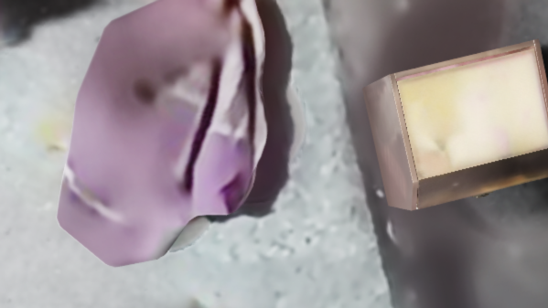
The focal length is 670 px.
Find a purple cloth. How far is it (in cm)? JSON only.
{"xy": [200, 107], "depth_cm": 47.3}
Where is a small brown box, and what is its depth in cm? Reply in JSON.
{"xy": [492, 114], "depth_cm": 48.2}
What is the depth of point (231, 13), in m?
0.490
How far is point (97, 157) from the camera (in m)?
0.489
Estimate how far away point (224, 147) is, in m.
0.479
